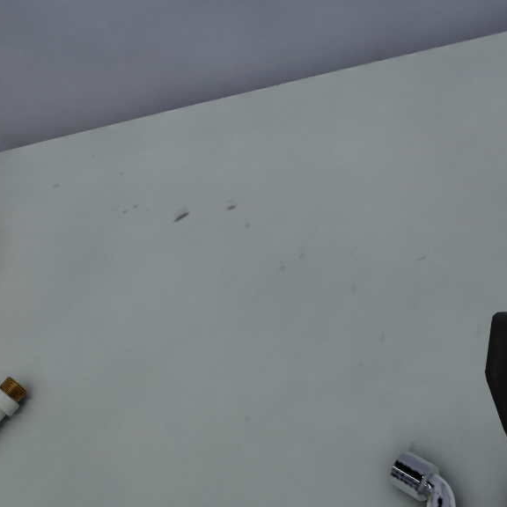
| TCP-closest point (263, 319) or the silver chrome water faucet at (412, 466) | silver chrome water faucet at (412, 466) |
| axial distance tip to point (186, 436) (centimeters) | 23.0 |
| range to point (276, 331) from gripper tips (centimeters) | 39.3 |
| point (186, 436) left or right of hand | left |
